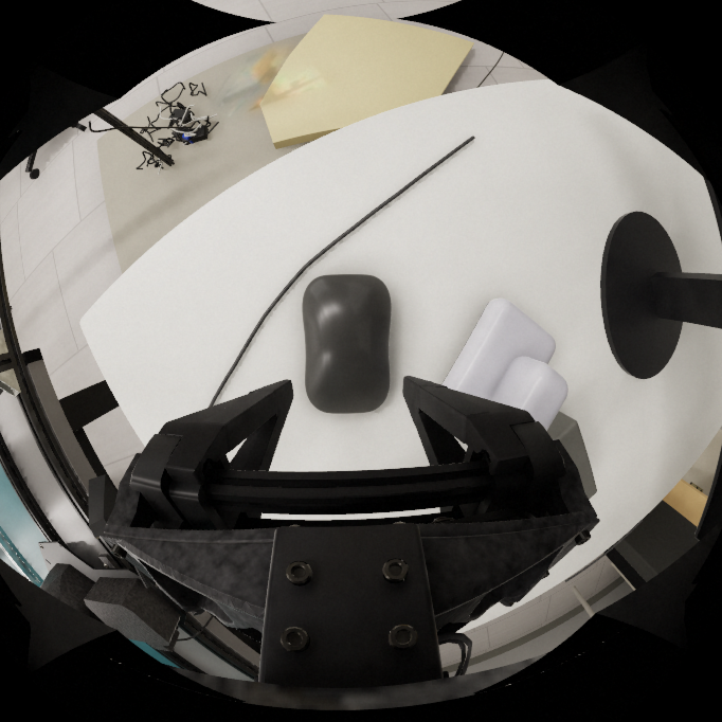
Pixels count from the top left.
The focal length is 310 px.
**Question:** Estimate the camera's range to the surface at (382,285).
[A] 33.3 cm
[B] 20.5 cm
[C] 12.7 cm
**Answer:** B

**Question:** Estimate the camera's range to the mouse at (359,321).
[A] 19.5 cm
[B] 28.3 cm
**Answer:** A

**Question:** Estimate the camera's range to the surface at (19,267).
[A] 115.2 cm
[B] 50.2 cm
[C] 174.5 cm
[D] 76.0 cm
**Answer:** D

**Question:** Estimate the camera's range to the surface at (448,185).
[A] 10.0 cm
[B] 46.2 cm
[C] 21.5 cm
[D] 99.4 cm
**Answer:** C

**Question:** Estimate the camera's range to the surface at (548,520).
[A] 9.8 cm
[B] 6.2 cm
**Answer:** B

**Question:** Estimate the camera's range to the surface at (285,489).
[A] 24.1 cm
[B] 13.9 cm
[C] 8.0 cm
[D] 4.6 cm
**Answer:** C

**Question:** does the surface at (294,282) exceed 40 cm in distance from the camera
[A] No
[B] Yes
**Answer:** A

